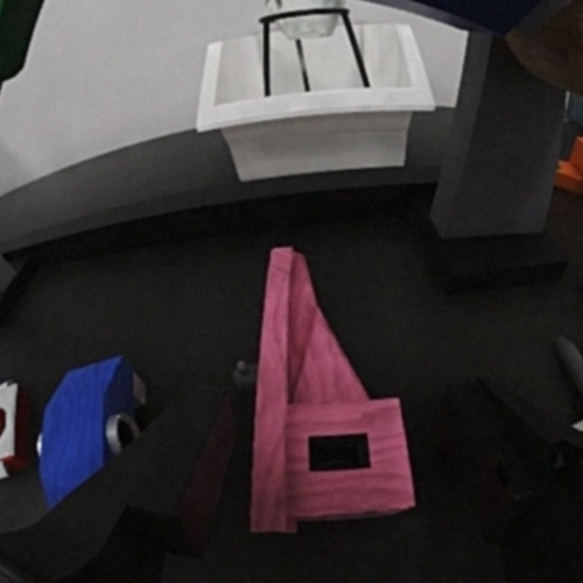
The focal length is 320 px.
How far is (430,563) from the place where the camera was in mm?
65

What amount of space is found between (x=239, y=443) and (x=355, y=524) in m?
0.049

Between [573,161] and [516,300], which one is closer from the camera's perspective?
[516,300]

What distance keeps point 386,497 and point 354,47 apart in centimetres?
29.2

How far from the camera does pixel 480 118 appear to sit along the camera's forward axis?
9.5cm

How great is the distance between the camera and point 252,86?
0.280 m

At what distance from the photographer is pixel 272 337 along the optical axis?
0.310ft

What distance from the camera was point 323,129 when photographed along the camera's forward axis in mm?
202

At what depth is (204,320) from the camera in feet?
0.484

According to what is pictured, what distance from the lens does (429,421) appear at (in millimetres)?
98

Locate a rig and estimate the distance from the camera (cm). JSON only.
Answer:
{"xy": [476, 214], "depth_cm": 12.7}

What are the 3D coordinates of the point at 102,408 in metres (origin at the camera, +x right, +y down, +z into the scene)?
(-0.061, 0.038, 0.086)

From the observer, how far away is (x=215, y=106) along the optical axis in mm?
181

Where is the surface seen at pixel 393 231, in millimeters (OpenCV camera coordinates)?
(57, -34, 172)

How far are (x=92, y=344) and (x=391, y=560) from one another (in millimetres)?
164

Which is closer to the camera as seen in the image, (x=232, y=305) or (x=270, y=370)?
(x=270, y=370)

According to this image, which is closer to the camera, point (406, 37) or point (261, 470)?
point (261, 470)

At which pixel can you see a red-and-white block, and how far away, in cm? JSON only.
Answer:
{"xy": [12, 450], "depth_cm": 9.3}
